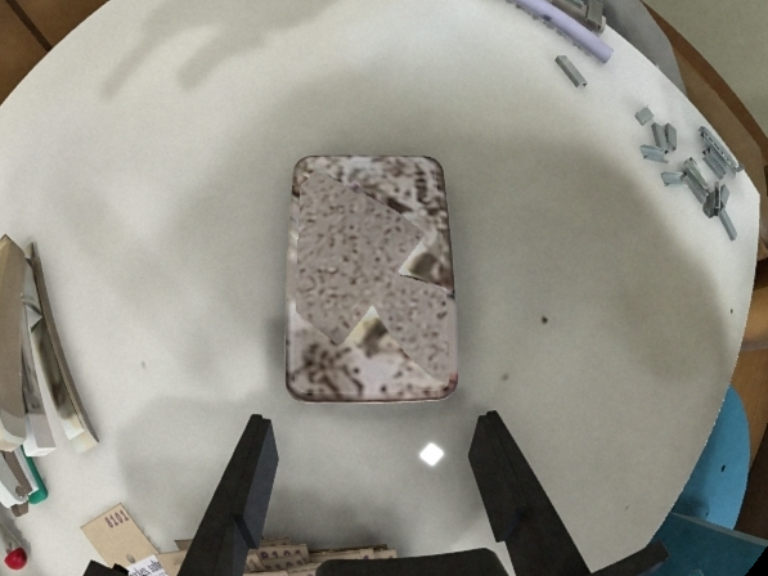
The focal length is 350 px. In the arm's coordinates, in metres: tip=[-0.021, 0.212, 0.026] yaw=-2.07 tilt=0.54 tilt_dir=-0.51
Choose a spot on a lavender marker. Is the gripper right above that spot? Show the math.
Lavender marker: pixel (543, 10)
Where the gripper would land: (373, 432)
Offset right in the image ≈ 0.131 m
Offset up in the image ≈ 0.256 m
Image right, in the arm's axes = (cos(yaw), sin(yaw)) = (cos(-2.07), sin(-2.07)) = (-0.479, -0.878)
Image up, in the arm's axes = (-sin(yaw), cos(yaw)) = (0.878, -0.479)
Move = offset right × image right + offset up × image up = 0.131 × (-0.479, -0.878) + 0.256 × (0.878, -0.479) = (0.162, -0.238) m
Goal = tip + move = (-0.021, 0.212) + (0.162, -0.238) = (0.141, -0.026) m
Length of the move = √(0.162² + (-0.238)²) = 0.288 m
Lined up (within 0.02 m)? 0.288 ≥ 0.02, so no
